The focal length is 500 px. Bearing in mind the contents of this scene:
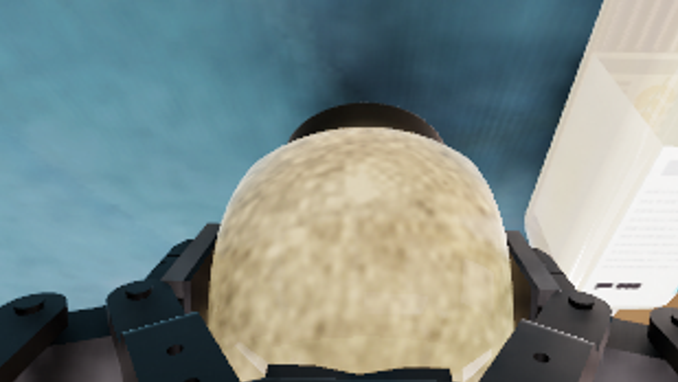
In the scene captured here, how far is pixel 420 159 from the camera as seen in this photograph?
13.5 centimetres

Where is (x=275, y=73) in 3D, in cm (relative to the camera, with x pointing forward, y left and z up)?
(20.2, 2.5, 4.9)

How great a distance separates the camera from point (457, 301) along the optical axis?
11.4 centimetres

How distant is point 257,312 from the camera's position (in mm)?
117

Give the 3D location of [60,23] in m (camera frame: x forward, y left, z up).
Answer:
(0.189, 0.103, 0.064)

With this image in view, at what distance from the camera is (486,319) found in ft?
0.379

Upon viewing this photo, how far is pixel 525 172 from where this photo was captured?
240 millimetres

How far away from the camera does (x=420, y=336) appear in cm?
11.1

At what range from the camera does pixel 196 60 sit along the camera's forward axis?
199 mm

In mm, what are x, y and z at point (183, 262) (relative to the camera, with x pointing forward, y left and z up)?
(126, 36, -15)

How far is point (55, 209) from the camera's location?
0.896ft

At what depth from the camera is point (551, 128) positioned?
21.8 cm
